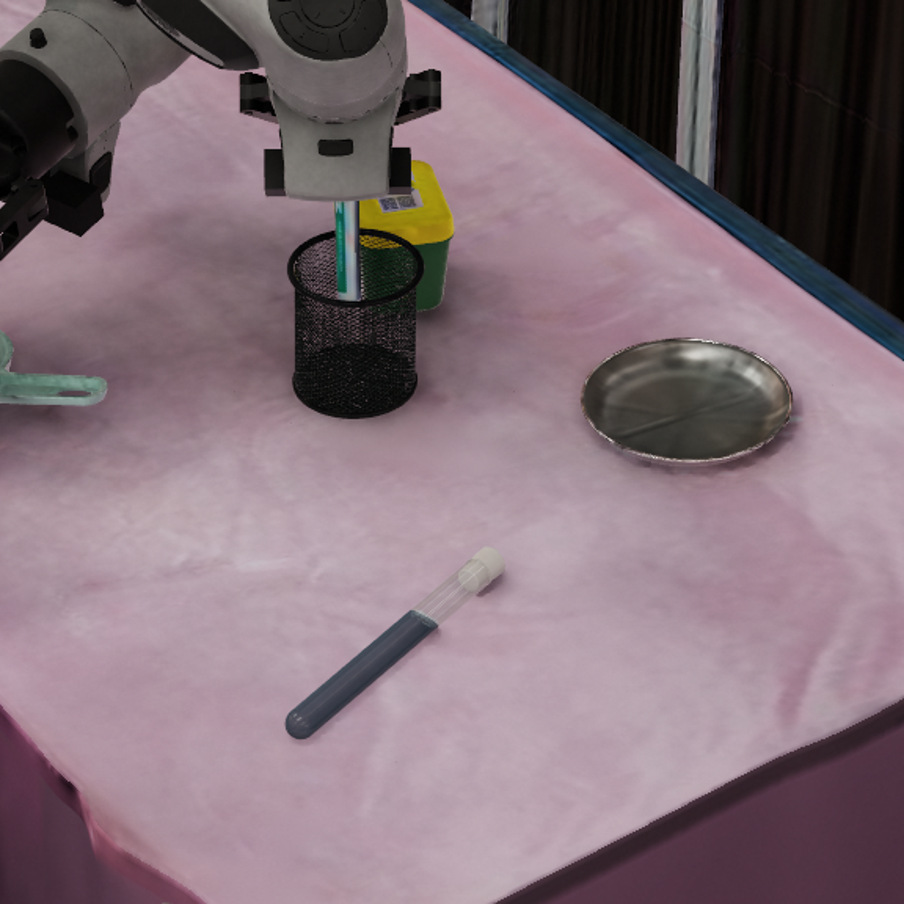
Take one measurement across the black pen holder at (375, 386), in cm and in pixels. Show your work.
Actual size ≈ 8.0 cm
Edge pixels: (295, 323), (415, 323)
Apparent size = 415 - 295 = 120 px
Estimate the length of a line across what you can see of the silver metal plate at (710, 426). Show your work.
Actual size ≈ 14.0 cm
Edge pixels: (580, 401), (793, 401)
Apparent size = 793 - 580 = 213 px
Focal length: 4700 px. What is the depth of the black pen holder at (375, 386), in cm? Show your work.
Distance = focal length · actual size / apparent size = 4700 · 8.0 / 120 = 313.3 cm
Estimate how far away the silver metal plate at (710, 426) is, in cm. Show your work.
Distance = focal length · actual size / apparent size = 4700 · 14.0 / 213 = 308.9 cm
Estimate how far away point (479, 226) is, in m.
3.286
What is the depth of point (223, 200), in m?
3.322
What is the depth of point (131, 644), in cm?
291.6
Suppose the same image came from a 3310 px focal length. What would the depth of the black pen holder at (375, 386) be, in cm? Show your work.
Distance = focal length · actual size / apparent size = 3310 · 8.0 / 120 = 220.7 cm
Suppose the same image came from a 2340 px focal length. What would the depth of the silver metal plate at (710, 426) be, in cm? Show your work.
Distance = focal length · actual size / apparent size = 2340 · 14.0 / 213 = 153.8 cm
